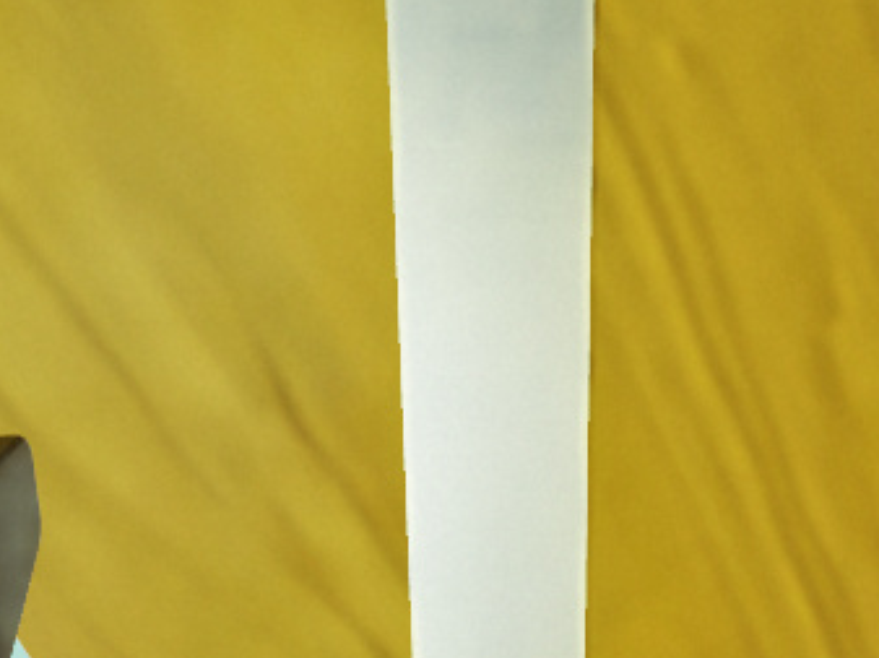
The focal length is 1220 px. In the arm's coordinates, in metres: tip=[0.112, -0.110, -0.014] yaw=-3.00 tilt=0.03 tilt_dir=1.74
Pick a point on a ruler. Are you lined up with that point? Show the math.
Ruler: pixel (505, 641)
Spot straight below the gripper: (468, 243)
Offset right in the image: about 0.006 m
Offset up in the image: about -0.064 m
Image right, in the arm's axes = (cos(yaw), sin(yaw)) = (cos(-3.00), sin(-3.00)) = (-0.990, -0.141)
Image up, in the arm's axes = (-sin(yaw), cos(yaw)) = (0.141, -0.990)
Move = offset right * image right + offset up * image up = 0.006 * (-0.990, -0.141) + (-0.064) * (0.141, -0.990) = (-0.015, 0.063) m
Target = tip + move = (0.112, -0.110) + (-0.015, 0.063) = (0.097, -0.047) m
Length of the move = sqrt((-0.015)^2 + 0.063^2) = 0.065 m
Lined up (within 0.02 m)? 0.065 >= 0.02, so no
